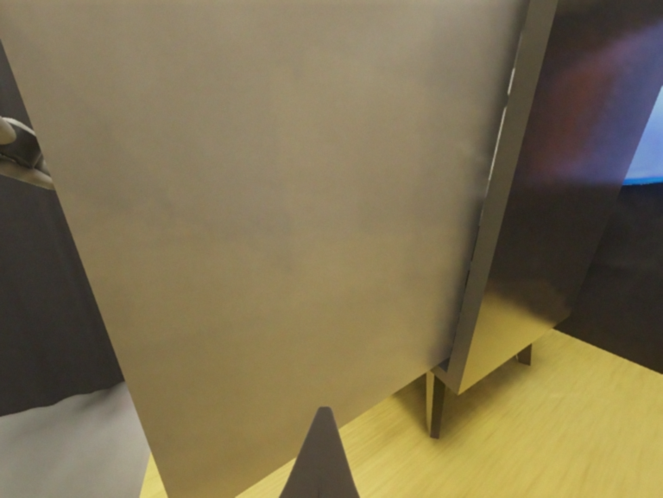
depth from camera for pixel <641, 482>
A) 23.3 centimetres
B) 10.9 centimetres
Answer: A
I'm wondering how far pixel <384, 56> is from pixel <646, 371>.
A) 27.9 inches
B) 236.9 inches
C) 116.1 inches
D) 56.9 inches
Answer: A
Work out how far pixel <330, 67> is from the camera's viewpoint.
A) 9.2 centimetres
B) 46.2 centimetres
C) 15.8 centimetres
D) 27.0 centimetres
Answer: A
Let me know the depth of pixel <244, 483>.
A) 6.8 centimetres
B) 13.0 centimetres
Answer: B
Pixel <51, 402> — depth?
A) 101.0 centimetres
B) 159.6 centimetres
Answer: A
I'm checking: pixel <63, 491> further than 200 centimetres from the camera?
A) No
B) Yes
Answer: A
